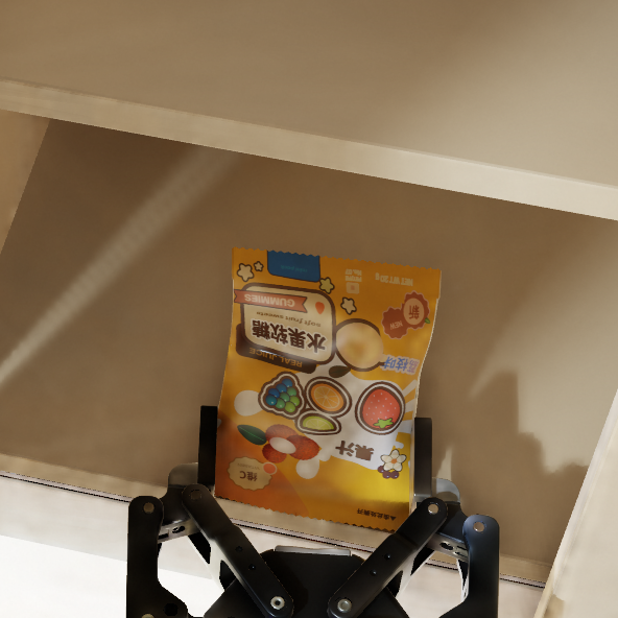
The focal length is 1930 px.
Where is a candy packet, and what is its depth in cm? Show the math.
Location: (288, 416)
Edge pixels: (307, 516), (337, 259)
Size in pixels = √((337 − 307)² + (516 − 259)²) = 259 px
Physical size ≈ 10.7 cm
Depth = focal length × physical size / size in pixels = 1930 × 10.7 / 259 = 79.7 cm
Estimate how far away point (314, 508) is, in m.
0.80
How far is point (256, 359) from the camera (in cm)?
80.5
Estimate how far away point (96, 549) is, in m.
0.88
